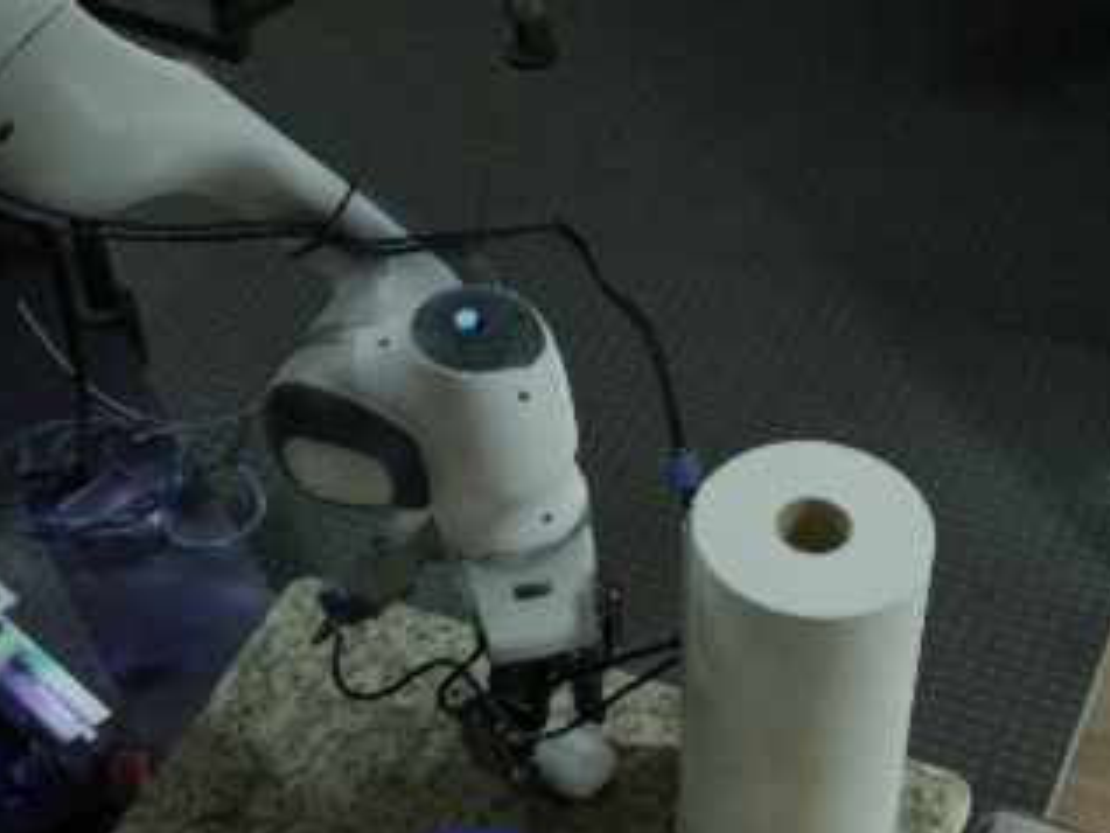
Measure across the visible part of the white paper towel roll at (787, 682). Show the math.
Physical size ≈ 13.7 cm
Edges: (679, 676), (913, 689)
Apparent size = √((913 − 679)² + (689 − 676)²) = 234 px
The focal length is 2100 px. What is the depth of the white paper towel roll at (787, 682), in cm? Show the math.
Depth = focal length × physical size ÷ apparent size = 2100 × 13.7 ÷ 234 = 122.9 cm
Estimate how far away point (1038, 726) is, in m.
2.635
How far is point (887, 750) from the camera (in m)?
1.185
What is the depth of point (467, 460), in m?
1.126
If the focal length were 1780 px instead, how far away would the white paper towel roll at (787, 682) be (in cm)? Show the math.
Depth = focal length × physical size ÷ apparent size = 1780 × 13.7 ÷ 234 = 104.2 cm
